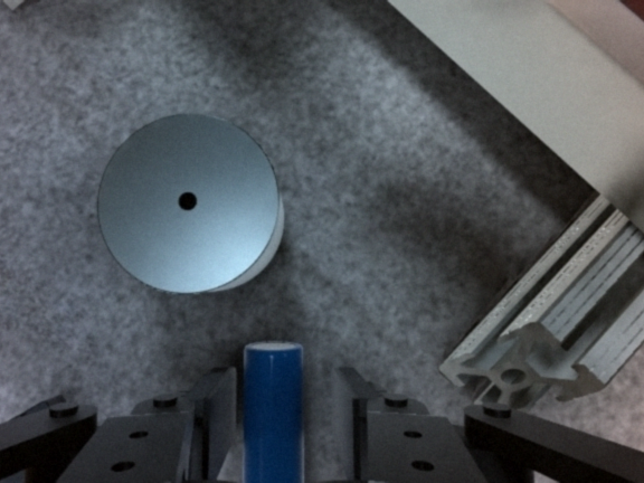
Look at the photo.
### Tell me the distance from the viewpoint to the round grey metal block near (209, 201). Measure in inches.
3.8 inches

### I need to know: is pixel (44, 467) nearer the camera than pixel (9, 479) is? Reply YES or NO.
YES

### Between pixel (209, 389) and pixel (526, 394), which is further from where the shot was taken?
pixel (526, 394)

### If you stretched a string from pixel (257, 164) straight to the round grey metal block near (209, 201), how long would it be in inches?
0.6 inches

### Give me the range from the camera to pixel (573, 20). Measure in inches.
3.1 inches

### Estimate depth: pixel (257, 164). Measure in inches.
3.9 inches

